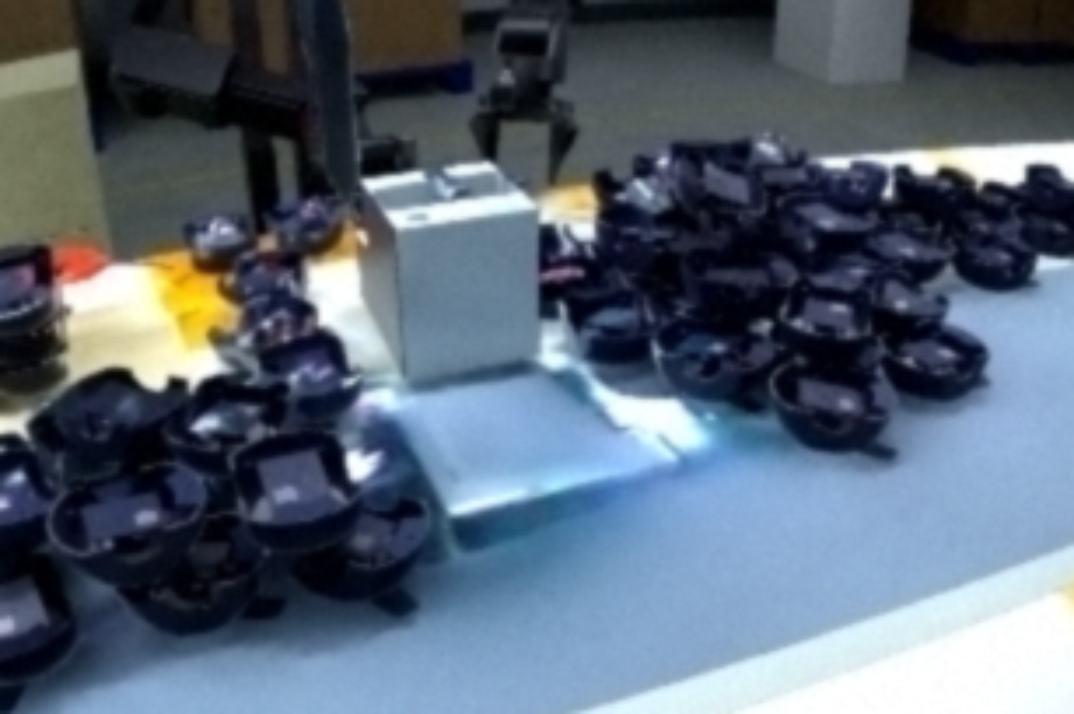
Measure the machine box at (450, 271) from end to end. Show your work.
True size: about 18.0 cm
Opposite edges: (438, 168), (463, 367)
Size in the image = sqrt((463 - 438)^2 + (367 - 168)^2) = 201 px
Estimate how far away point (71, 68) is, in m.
2.15
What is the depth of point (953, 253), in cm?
108.0
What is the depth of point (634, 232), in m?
1.01
